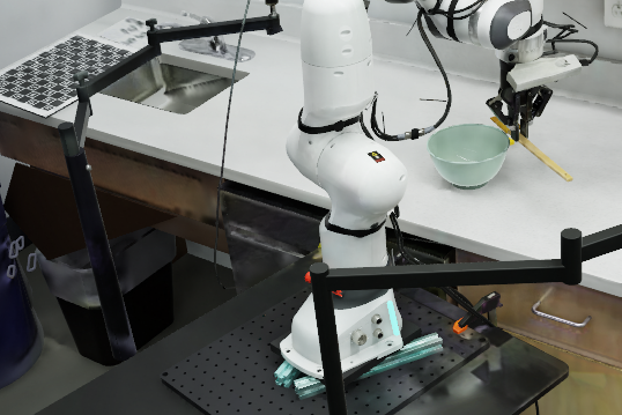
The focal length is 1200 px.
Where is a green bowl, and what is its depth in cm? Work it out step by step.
Position in the image: (472, 163)
Endpoints: (430, 156), (505, 156)
Span in the image = 505 - 430 = 75 px
Real span ≈ 14.7 cm
Distance = focal length · real span / span in the image = 1200 · 14.7 / 75 = 235.2 cm
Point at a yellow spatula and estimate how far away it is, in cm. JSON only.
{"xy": [552, 162], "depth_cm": 222.8}
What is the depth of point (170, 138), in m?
2.80
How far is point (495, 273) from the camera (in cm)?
151.2
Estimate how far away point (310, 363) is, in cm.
203.0
